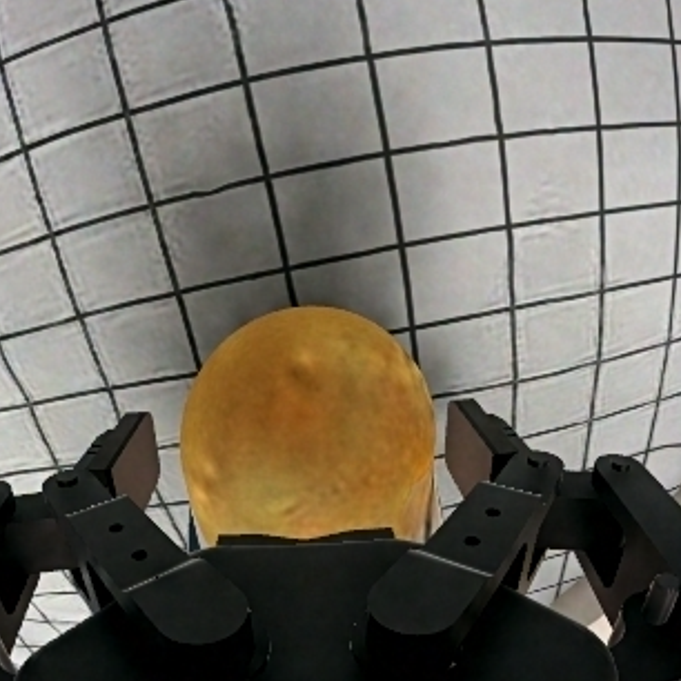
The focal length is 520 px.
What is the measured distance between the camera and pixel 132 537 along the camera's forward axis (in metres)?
0.074

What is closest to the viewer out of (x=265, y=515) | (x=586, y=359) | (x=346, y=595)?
(x=346, y=595)

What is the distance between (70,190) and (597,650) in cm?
21.8

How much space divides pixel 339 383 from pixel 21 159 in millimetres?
157

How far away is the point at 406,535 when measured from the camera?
0.153m

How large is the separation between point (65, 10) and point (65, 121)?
0.045 m

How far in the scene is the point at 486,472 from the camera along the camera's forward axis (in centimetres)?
11.6

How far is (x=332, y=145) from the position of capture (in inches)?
7.39

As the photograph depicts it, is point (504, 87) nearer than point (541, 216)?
Yes

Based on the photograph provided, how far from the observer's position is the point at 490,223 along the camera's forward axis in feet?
0.680

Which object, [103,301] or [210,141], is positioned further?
[103,301]

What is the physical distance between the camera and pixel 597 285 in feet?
0.733

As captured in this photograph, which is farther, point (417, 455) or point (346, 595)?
point (417, 455)

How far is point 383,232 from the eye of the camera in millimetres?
205

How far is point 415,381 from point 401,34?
4.98 inches

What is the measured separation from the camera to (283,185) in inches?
7.58

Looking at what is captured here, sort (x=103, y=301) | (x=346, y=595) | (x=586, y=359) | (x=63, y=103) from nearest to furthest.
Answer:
(x=346, y=595) → (x=63, y=103) → (x=103, y=301) → (x=586, y=359)

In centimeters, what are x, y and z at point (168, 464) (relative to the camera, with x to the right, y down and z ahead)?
(-8.6, 6.2, 24.8)

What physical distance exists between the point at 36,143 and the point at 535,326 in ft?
0.754

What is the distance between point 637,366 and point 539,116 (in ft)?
0.463

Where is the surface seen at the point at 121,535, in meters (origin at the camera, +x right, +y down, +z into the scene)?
(-0.034, 0.031, 0.074)

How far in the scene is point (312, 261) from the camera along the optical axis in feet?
0.679

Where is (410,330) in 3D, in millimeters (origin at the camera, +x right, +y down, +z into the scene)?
(30, -4, 226)
